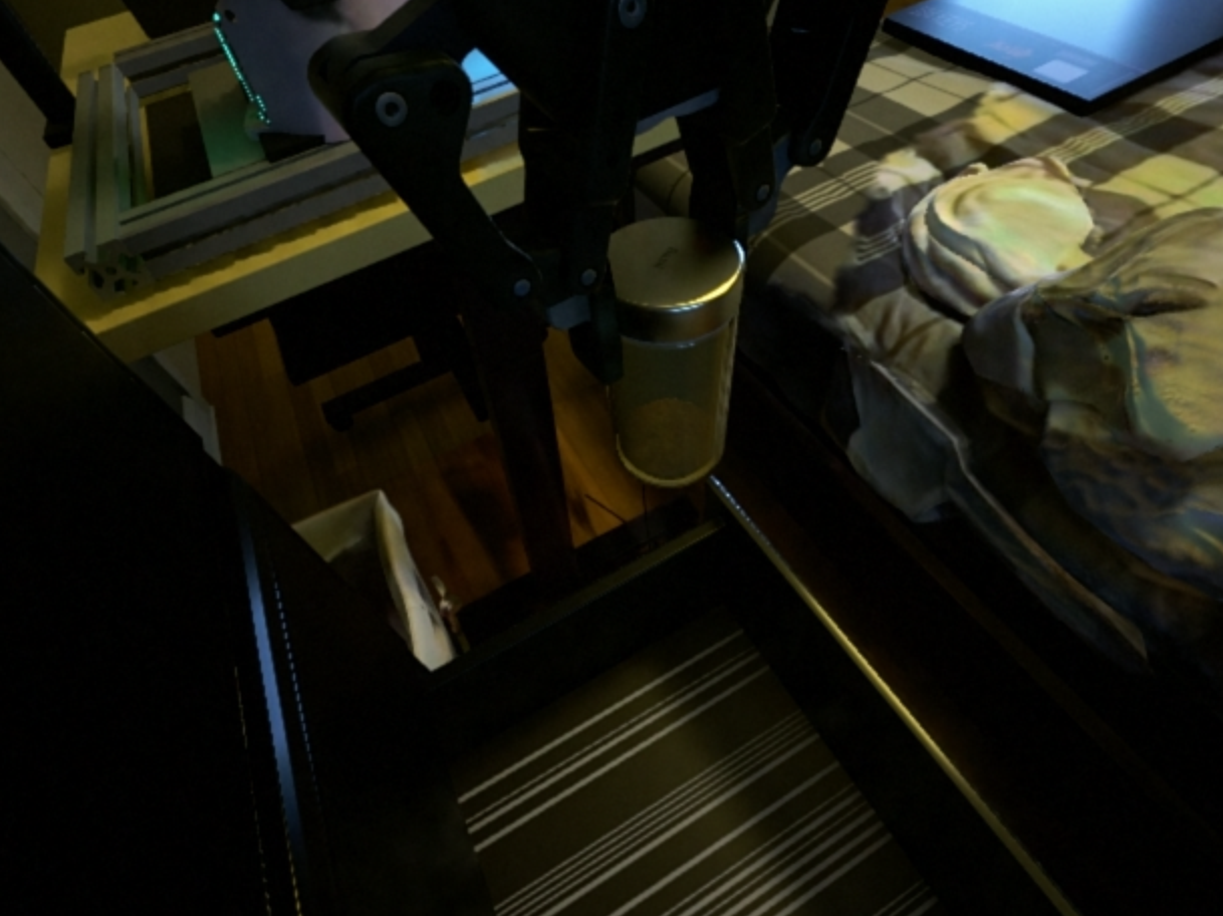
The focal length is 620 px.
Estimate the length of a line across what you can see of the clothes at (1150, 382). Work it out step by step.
Physical size ≈ 28.3 cm
Edges: (1110, 536), (1197, 209)
Size in pixels = √((1197 − 1110)² + (536 − 209)²) = 338 px
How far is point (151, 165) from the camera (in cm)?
62.5
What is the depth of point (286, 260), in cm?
49.6
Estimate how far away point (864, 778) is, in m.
0.46
